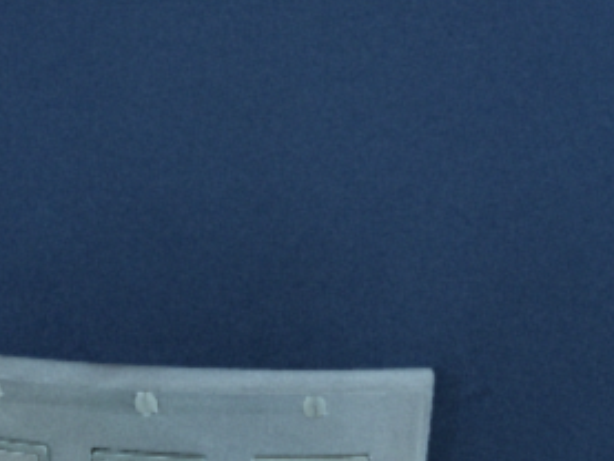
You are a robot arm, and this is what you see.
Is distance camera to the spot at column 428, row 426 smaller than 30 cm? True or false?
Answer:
true
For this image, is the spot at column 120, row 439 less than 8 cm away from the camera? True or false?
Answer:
false
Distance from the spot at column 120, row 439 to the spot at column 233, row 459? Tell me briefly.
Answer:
Around 3.2 cm, point to point.
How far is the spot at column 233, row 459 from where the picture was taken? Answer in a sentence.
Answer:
I'd say 15.2 cm.
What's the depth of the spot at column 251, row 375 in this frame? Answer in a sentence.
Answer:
Its depth is about 15.4 cm.
